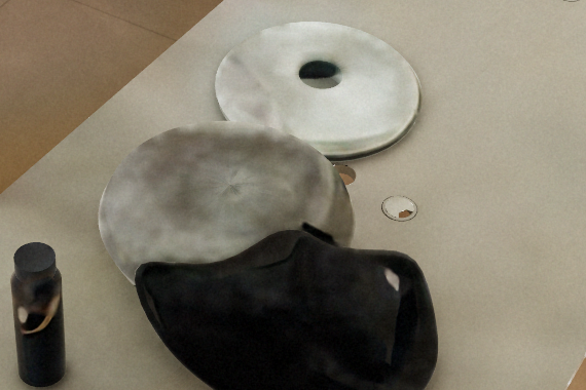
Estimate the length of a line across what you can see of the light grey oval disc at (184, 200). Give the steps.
Physical size ≈ 40.4 cm
Endpoints: (98, 216), (338, 173)
Size in the image = sqrt((338 - 98)^2 + (216 - 173)^2) = 244 px
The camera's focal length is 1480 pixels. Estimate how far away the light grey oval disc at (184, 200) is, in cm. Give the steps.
Depth = focal length * physical size / size in the image = 1480 * 40.4 / 244 = 245.0 cm
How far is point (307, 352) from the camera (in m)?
2.22
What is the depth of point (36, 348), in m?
2.18
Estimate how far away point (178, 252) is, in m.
2.31
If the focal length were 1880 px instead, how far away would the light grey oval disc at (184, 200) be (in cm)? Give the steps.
Depth = focal length * physical size / size in the image = 1880 * 40.4 / 244 = 311.3 cm
